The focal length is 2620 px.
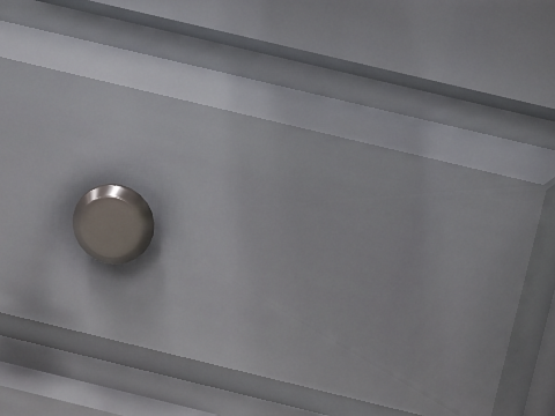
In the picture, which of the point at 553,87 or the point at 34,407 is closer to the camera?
the point at 553,87

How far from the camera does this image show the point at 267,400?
767 millimetres

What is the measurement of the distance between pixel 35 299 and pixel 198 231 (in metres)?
0.05

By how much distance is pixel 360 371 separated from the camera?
75.5 cm

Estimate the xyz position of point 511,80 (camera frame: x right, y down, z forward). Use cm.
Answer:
(6.5, -3.5, 72.5)

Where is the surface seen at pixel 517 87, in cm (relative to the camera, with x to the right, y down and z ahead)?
(6.6, -3.3, 72.6)

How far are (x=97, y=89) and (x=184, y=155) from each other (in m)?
0.03

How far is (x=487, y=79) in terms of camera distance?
0.73 meters

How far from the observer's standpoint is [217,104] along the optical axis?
2.427 feet

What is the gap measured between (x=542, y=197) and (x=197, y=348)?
11.0 cm

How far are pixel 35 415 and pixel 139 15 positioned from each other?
0.409 feet

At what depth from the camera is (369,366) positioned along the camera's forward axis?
754mm

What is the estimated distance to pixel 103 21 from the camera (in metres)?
0.74

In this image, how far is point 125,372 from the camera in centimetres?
77.0

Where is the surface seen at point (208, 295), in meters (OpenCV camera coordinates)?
(-0.020, 0.025, 0.755)

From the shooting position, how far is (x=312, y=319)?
0.75 metres

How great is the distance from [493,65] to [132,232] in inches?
4.39

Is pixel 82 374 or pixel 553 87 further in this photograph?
pixel 82 374

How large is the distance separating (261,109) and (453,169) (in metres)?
0.06

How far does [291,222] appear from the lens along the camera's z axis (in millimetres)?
745
